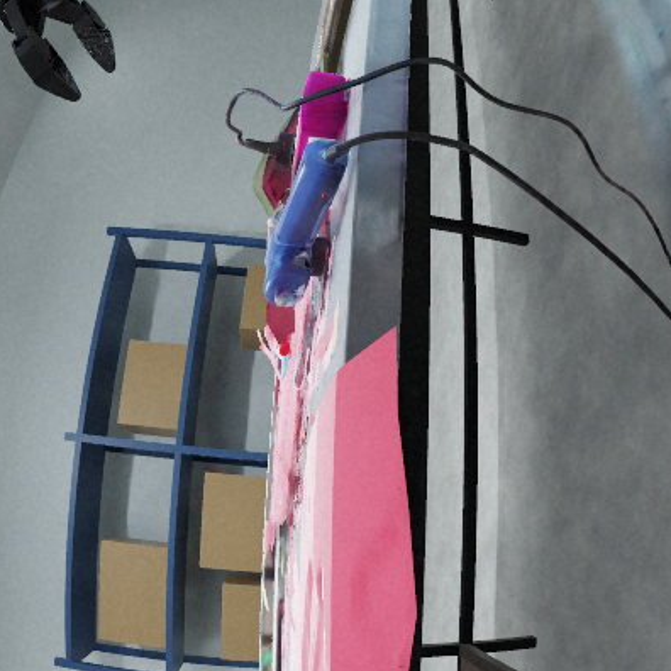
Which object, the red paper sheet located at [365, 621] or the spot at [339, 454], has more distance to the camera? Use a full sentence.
When the red paper sheet located at [365, 621] and the spot at [339, 454] are compared by camera distance, the farther is the spot at [339, 454].
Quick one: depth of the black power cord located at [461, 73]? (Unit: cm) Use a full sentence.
Seen from the camera, the black power cord located at [461, 73] lies at a depth of 28.2 cm.
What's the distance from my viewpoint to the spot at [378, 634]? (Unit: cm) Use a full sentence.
In camera coordinates, the spot at [378, 634] has a depth of 14.4 cm.
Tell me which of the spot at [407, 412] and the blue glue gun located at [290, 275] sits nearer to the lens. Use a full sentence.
Of the spot at [407, 412] and the blue glue gun located at [290, 275], the lower depth value goes to the spot at [407, 412].
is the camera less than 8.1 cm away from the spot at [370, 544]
no
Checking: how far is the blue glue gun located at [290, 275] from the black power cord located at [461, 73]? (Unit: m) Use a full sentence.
Measured point to point, the blue glue gun located at [290, 275] and the black power cord located at [461, 73] are 0.162 m apart.
